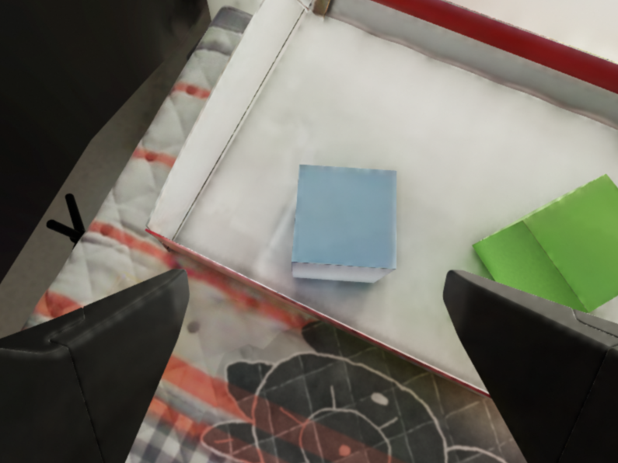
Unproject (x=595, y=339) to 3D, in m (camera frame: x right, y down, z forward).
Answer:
(0.050, 0.019, 0.063)

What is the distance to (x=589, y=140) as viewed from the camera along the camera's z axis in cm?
29.2

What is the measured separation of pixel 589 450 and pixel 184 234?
246 mm

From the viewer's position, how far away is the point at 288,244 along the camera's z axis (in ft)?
0.852

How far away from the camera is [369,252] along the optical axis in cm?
20.0

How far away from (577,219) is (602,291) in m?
0.042

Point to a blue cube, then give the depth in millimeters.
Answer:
(364, 217), 206 millimeters

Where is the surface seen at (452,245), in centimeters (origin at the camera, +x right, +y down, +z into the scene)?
(10.5, 1.1, 26.4)

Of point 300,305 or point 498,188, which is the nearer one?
point 300,305

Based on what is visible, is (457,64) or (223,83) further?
(457,64)

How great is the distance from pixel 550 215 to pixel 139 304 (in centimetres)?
22.2

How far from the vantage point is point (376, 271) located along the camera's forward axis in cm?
20.9

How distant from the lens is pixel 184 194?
251 mm

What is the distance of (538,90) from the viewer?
30.0cm

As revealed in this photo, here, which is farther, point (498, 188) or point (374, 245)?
point (498, 188)

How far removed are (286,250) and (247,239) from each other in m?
0.030

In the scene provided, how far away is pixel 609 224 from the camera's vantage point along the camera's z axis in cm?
20.8

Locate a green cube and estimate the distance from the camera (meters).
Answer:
(553, 258), 0.201 meters

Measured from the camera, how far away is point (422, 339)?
24.4 centimetres
